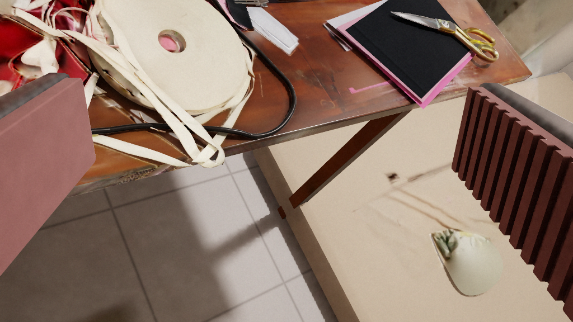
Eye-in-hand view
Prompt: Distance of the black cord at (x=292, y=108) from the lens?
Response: 530 mm

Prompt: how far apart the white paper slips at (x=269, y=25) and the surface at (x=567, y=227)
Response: 561 mm

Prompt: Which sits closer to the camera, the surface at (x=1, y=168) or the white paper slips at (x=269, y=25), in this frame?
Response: the surface at (x=1, y=168)

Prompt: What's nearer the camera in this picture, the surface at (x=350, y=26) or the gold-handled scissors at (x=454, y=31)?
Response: the surface at (x=350, y=26)

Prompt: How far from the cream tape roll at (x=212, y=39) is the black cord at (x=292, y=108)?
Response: 121 mm

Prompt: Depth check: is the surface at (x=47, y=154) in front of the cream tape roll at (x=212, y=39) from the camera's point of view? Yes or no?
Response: yes

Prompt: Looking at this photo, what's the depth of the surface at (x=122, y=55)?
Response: 435 mm

